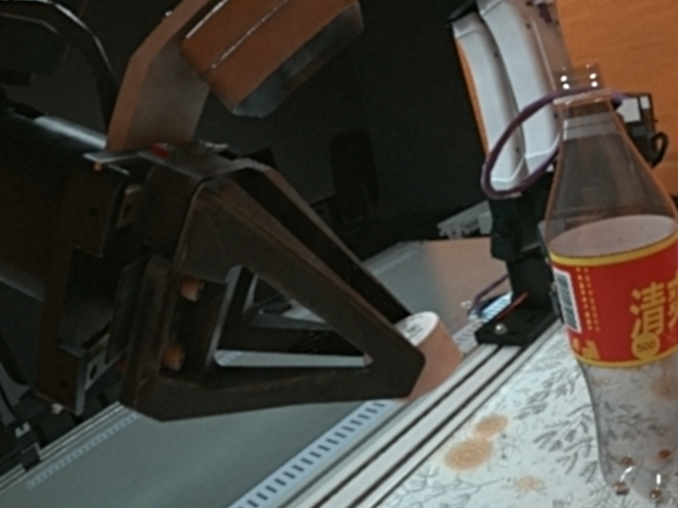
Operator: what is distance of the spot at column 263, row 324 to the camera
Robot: 19 cm
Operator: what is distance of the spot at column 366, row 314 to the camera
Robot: 14 cm
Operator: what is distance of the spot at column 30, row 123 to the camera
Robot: 15 cm
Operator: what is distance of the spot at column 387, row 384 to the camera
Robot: 15 cm
